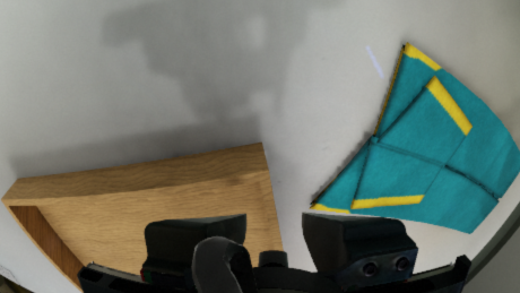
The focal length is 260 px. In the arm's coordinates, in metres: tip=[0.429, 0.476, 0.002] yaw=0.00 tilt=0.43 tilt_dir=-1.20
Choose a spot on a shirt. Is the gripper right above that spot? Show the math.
Shirt: at (427, 169)
Spot straight below the gripper: (269, 196)
Error right in the picture: about 0.179 m
Error up in the picture: about -0.024 m (measured in the arm's xy plane; from this camera angle, the point appears above the landing spot)
Picture right, in the arm's axes = (cos(yaw), sin(yaw)) = (cos(0.00), sin(0.00)) = (1.000, 0.000)
Picture up, in the arm's axes = (-sin(yaw), cos(yaw)) = (0.000, 1.000)
Move = error right * picture right + error up * picture up = 0.179 * (1.000, 0.000) + (-0.024) * (0.000, 1.000) = (0.179, -0.024) m
Goal = tip + move = (0.429, 0.476) + (0.179, -0.024) = (0.608, 0.452) m
Length of the move = sqrt(0.179^2 + (-0.024)^2) = 0.181 m
Lined up (within 0.02 m)? 0.181 >= 0.02, so no
